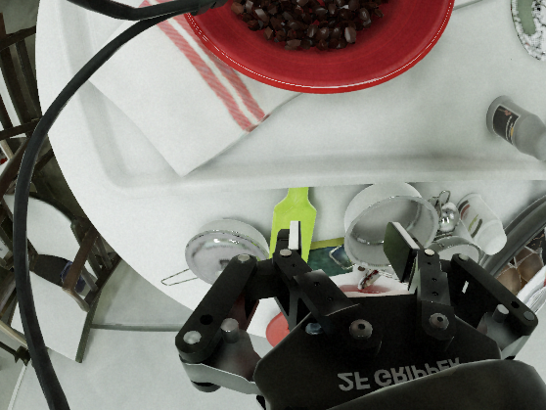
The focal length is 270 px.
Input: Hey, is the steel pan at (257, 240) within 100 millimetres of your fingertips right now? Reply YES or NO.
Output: NO.
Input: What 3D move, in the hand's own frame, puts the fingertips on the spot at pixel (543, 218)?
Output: Right by 288 millimetres, then down by 16 millimetres, then forward by 61 millimetres.
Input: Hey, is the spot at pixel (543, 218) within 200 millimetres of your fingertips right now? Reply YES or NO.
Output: NO.
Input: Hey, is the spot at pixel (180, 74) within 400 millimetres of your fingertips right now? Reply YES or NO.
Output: YES.
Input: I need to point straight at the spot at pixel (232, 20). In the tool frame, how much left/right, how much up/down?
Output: Left by 73 millimetres, then up by 139 millimetres.
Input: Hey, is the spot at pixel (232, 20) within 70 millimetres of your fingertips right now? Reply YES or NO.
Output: NO.
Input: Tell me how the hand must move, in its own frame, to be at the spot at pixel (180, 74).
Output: Left by 121 millimetres, then up by 108 millimetres, then forward by 50 millimetres.
